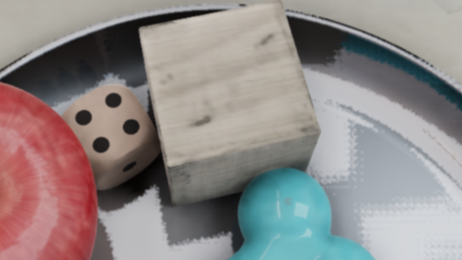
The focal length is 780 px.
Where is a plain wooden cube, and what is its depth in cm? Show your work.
Location: (221, 106)
Edge pixels: (155, 117), (307, 86)
Apparent size = sqrt((307 - 155)^2 + (117 - 86)^2) = 155 px
Actual size ≈ 4.8 cm
Depth = focal length * actual size / apparent size = 780 * 4.8 / 155 = 24.2 cm
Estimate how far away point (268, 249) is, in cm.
24.3
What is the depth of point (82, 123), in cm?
26.0
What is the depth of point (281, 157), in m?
0.250
